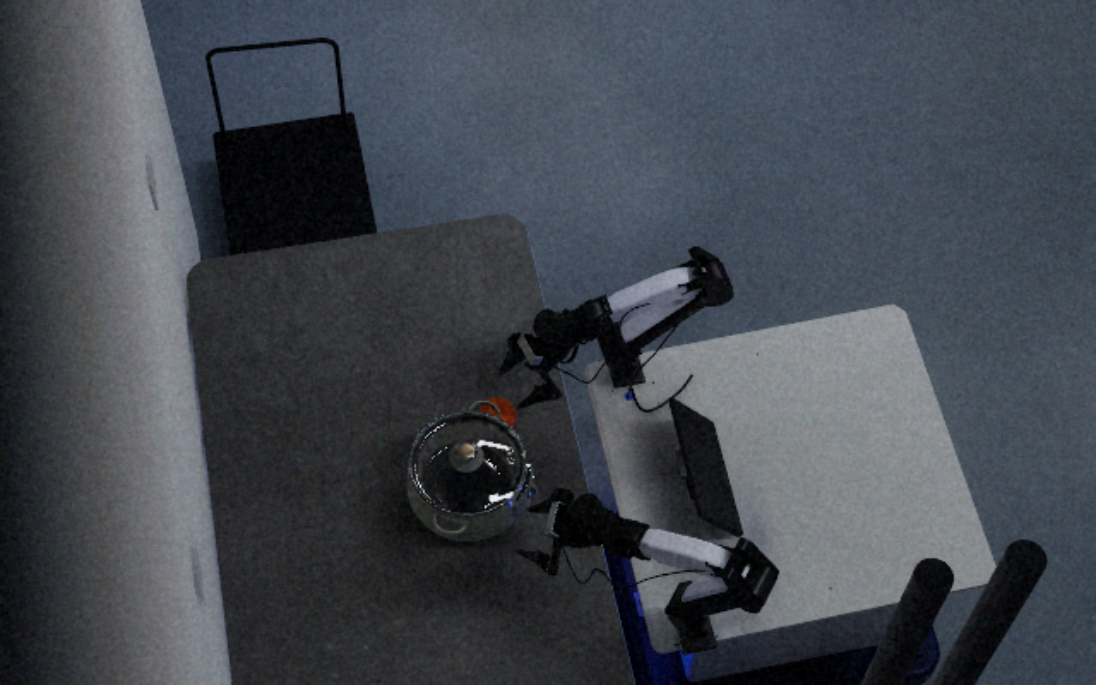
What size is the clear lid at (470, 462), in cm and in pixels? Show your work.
Physical size ~ 23.6 cm
Endpoints: (407, 462), (525, 462)
Size in pixels = 525 - 407 = 118 px
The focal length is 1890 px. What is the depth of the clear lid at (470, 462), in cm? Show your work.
Depth = focal length * physical size / size in pixels = 1890 * 23.6 / 118 = 378.0 cm
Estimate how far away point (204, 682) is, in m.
3.098
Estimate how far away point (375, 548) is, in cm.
383.9
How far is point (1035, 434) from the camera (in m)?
4.869
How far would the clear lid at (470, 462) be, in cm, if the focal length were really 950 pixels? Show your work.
Depth = focal length * physical size / size in pixels = 950 * 23.6 / 118 = 190.0 cm
